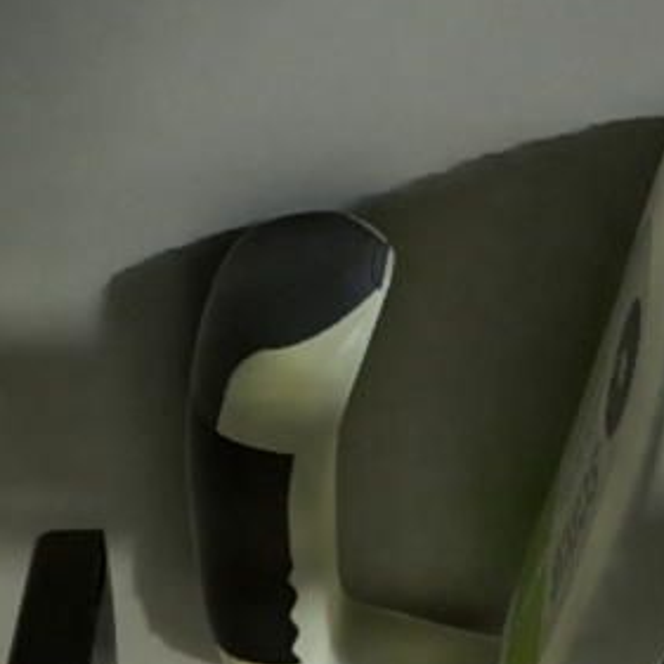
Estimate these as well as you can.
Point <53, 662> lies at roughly 12.2 cm from the camera.
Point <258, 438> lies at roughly 14.1 cm from the camera.
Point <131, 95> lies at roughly 12.3 cm from the camera.
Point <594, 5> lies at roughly 12.0 cm from the camera.
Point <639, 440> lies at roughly 12.1 cm from the camera.
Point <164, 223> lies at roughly 13.5 cm from the camera.
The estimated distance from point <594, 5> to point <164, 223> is 4.1 cm.
